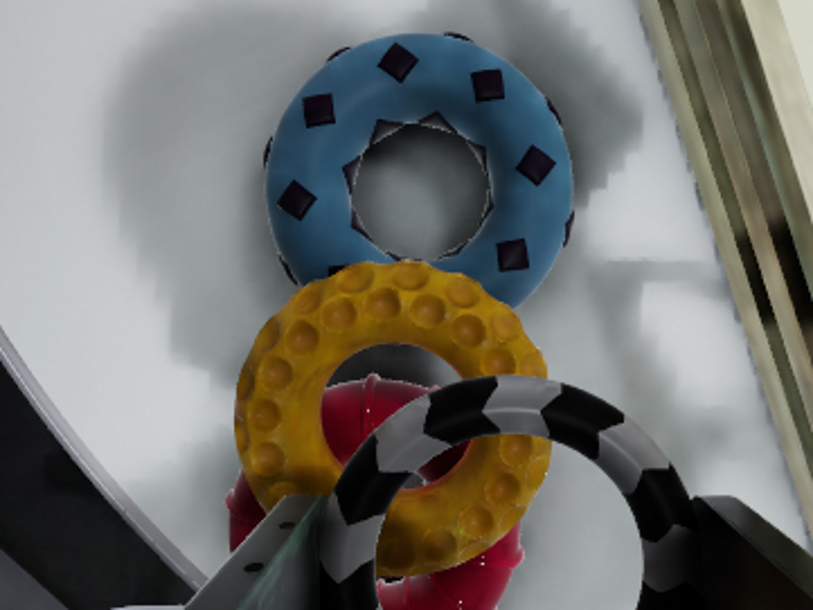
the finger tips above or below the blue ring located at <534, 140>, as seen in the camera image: below
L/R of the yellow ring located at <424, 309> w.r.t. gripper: left
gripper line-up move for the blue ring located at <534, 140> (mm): right 13; up 87
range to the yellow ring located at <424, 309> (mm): 141
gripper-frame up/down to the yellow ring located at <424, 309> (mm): up 38
